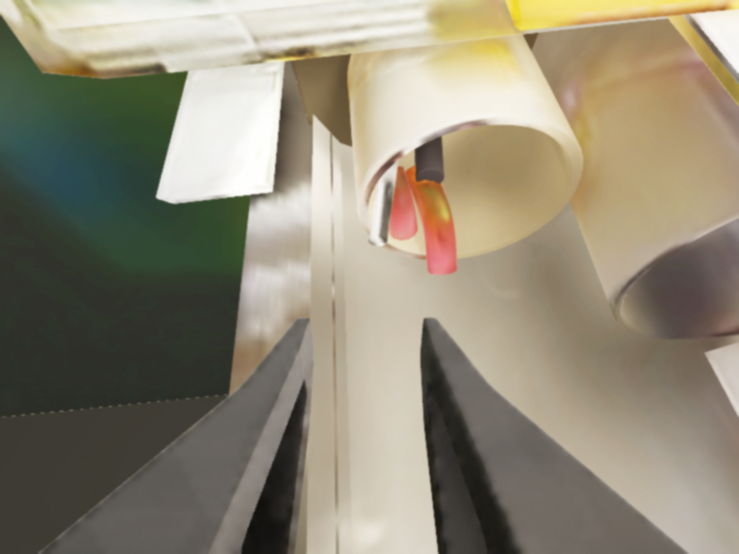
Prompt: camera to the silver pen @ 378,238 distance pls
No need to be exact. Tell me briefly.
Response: 0.17m or so.

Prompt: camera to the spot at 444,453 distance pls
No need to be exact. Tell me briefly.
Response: 0.10m or so.

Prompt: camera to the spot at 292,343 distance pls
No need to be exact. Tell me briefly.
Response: 0.10m or so.

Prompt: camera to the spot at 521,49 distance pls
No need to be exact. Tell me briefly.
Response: 0.19m or so.

